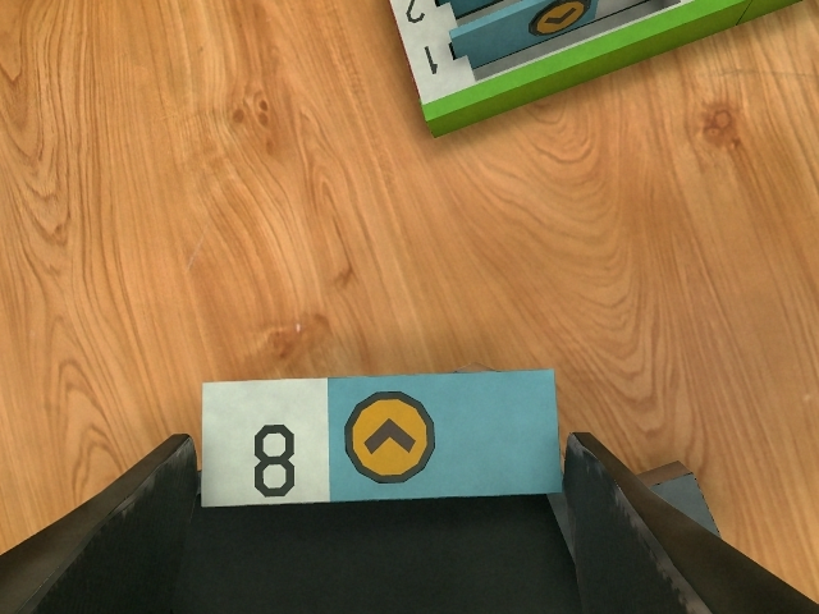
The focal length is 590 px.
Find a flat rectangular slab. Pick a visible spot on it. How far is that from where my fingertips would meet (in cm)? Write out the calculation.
Where the fingertips would meet: pixel (382, 496), depth ~ 12.8 cm
Flat rectangular slab: pixel (379, 445), depth ~ 12.4 cm
Ahead = object depth - fingertip depth = 12.4 - 12.8 = -0.4 cm
Right of the fingertips ~ 0.0 cm
Down from the fingertips ~ -1.2 cm
Distance = sqrt(ahead**2 + right**2 + down**2) = sqrt((-0.4)**2 + 0.0**2 + (-1.2)**2) = 1.3 cm
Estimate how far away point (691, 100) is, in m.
0.203
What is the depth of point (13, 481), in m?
0.251
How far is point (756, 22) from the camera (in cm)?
20.0
